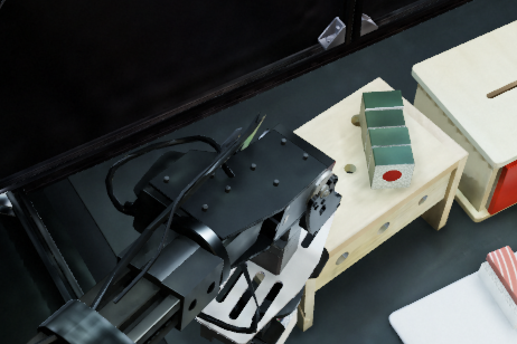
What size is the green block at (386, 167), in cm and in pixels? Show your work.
Real size ~ 4.5 cm
Edge pixels: (368, 168), (415, 166)
Apparent size = sqrt((415 - 368)**2 + (168 - 166)**2) = 47 px
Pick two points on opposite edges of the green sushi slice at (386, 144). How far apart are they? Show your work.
Real size ~ 4.2 cm
Edge pixels: (366, 149), (410, 140)
Apparent size = sqrt((410 - 366)**2 + (149 - 140)**2) = 45 px
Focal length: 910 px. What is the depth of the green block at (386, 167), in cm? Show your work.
Distance from the camera = focal length * real size / apparent size = 910 * 4.5 / 47 = 87.1 cm
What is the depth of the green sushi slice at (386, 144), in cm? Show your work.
Distance from the camera = focal length * real size / apparent size = 910 * 4.2 / 45 = 84.9 cm
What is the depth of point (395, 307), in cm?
93.1
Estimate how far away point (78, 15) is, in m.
0.874
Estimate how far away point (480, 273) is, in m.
0.935
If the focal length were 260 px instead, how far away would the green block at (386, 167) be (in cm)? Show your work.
Distance from the camera = focal length * real size / apparent size = 260 * 4.5 / 47 = 24.9 cm
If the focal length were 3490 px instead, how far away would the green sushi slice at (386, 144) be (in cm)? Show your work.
Distance from the camera = focal length * real size / apparent size = 3490 * 4.2 / 45 = 325.7 cm
